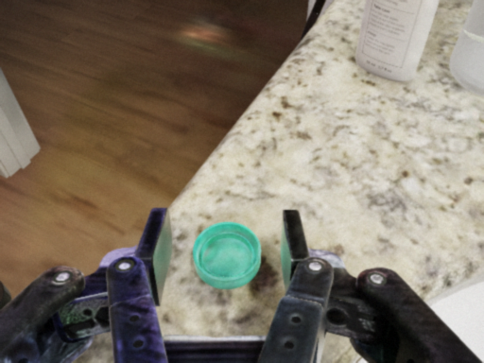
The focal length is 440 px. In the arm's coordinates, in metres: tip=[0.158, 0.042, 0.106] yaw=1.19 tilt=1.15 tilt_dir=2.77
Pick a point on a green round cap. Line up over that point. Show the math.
Green round cap: at (230, 247)
Going straight down, the gripper lands at: (227, 252)
Error right in the picture: about 0.001 m
Error up in the picture: about 0.003 m
Picture right, in the arm's axes = (cos(yaw), sin(yaw)) = (cos(1.19), sin(1.19)) = (0.372, 0.928)
Picture up, in the arm's axes = (-sin(yaw), cos(yaw)) = (-0.928, 0.372)
Move = error right * picture right + error up * picture up = 0.001 * (0.372, 0.928) + 0.003 * (-0.928, 0.372) = (-0.002, 0.002) m
New position = tip + move = (0.158, 0.042) + (-0.002, 0.002) = (0.156, 0.044) m
Distance to move = sqrt((-0.002)^2 + 0.002^2) = 0.003 m
Lined up to begin with (within 0.02 m)? 0.003 < 0.02, so yes
